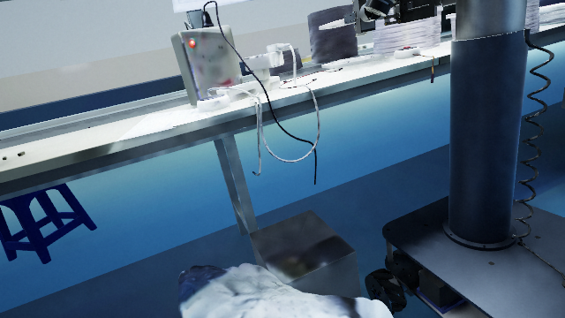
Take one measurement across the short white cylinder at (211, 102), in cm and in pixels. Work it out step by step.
True span ≈ 8.7 cm
Opposite edges: (196, 106), (230, 99)
Apparent span = sqrt((230 - 196)^2 + (106 - 99)^2) = 35 px
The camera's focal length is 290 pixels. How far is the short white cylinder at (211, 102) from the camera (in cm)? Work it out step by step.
Distance from the camera = focal length * true span / apparent span = 290 * 8.7 / 35 = 72.1 cm
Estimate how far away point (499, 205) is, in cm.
78.4
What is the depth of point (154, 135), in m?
0.652
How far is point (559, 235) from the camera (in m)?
0.826
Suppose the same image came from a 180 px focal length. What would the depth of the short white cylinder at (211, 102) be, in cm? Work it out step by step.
Distance from the camera = focal length * true span / apparent span = 180 * 8.7 / 35 = 44.7 cm
